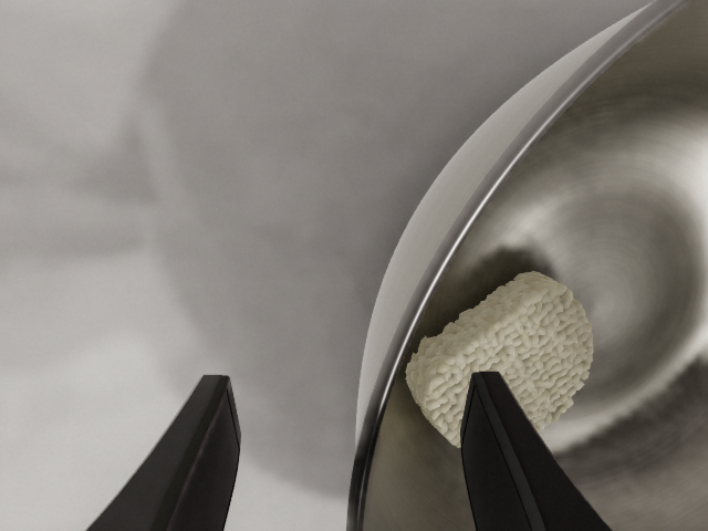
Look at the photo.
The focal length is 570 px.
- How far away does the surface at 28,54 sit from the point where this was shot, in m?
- 0.147m
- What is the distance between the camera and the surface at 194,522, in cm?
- 10.0cm
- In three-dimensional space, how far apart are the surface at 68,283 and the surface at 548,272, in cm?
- 15.3cm
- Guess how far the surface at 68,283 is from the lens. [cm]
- 16.7cm
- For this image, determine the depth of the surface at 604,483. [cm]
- 22.0cm
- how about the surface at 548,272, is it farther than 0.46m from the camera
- nope
